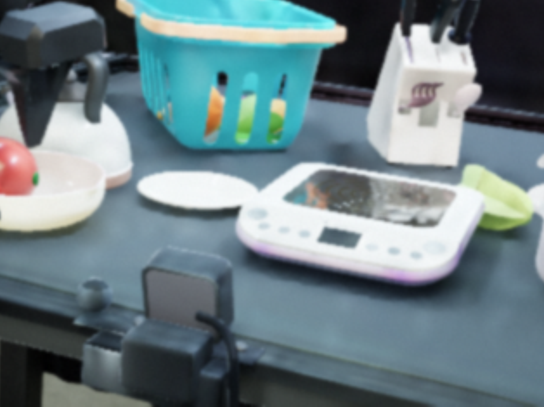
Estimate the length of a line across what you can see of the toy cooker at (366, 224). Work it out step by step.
Real span ≈ 15.7 cm
Endpoints: (244, 204), (467, 241)
Span in the image = √((467 − 244)² + (241 − 204)²) = 226 px
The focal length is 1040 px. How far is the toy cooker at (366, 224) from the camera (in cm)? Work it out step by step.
Distance from the camera = focal length × real span ÷ span in the image = 1040 × 15.7 ÷ 226 = 72.2 cm
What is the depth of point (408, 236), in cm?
70.4
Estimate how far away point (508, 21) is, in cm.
123.5
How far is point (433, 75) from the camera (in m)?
0.974
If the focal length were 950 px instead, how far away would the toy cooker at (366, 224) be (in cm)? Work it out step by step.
Distance from the camera = focal length × real span ÷ span in the image = 950 × 15.7 ÷ 226 = 66.0 cm
